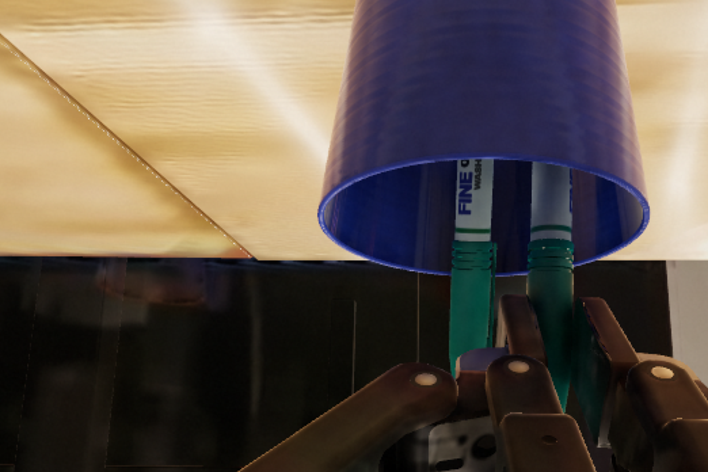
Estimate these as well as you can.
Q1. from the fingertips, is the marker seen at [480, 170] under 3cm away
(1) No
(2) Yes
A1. (1) No

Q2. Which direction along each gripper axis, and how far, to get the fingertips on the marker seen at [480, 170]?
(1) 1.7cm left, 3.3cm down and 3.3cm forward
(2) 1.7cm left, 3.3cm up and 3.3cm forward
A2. (2) 1.7cm left, 3.3cm up and 3.3cm forward

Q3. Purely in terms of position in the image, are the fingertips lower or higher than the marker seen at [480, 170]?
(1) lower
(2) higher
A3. (1) lower

